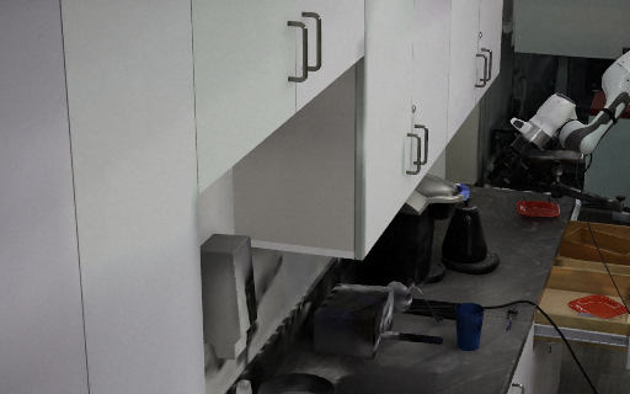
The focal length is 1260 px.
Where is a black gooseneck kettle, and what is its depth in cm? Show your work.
Pixel: (465, 240)
Endpoints: (464, 213), (464, 263)
Span in pixels = 263 - 213 = 50 px
Real span ≈ 15.8 cm
Depth = focal length · real span / span in pixels = 1260 · 15.8 / 50 = 398.2 cm
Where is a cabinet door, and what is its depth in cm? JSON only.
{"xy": [267, 102], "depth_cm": 219.4}
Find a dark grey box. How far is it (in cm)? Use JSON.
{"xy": [347, 319], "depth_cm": 341.9}
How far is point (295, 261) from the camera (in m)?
3.512
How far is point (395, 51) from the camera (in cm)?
303.8
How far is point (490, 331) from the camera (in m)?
3.608
